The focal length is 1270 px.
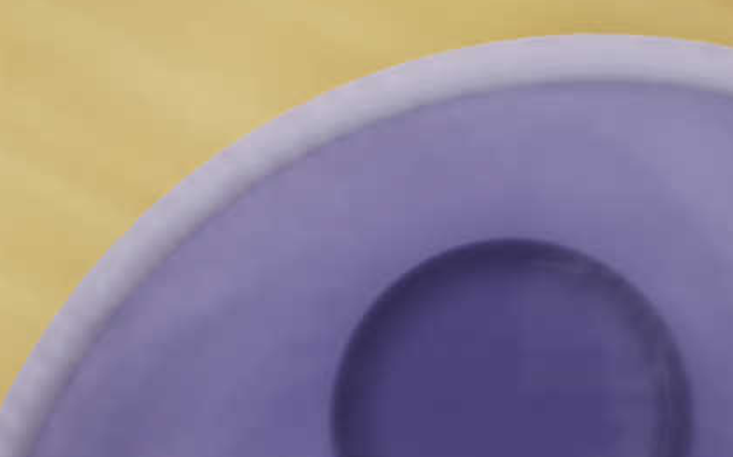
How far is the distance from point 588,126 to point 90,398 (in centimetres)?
4.1

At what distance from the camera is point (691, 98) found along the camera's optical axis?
0.08 meters

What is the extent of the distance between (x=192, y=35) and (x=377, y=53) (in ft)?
0.09

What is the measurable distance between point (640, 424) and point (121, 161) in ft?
0.27

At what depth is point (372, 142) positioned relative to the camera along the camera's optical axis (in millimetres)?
82

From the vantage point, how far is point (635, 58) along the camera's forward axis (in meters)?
0.07

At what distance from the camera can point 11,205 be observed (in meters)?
0.18

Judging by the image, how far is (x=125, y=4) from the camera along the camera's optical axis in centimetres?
18.2

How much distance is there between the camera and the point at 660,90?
75 millimetres

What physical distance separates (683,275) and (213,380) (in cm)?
6.3

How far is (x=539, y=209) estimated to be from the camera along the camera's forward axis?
0.507ft

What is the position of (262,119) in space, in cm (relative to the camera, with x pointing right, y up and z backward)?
(-1.5, 1.6, -18.1)

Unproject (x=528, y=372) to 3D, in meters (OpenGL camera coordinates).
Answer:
(0.023, -0.020, -0.177)

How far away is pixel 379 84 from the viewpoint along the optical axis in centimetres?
7.4

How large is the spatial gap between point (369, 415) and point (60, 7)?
0.07 m

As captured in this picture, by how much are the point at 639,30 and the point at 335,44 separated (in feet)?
0.14

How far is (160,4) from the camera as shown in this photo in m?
0.18

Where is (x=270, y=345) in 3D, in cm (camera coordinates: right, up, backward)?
(-1.0, -1.3, -14.1)
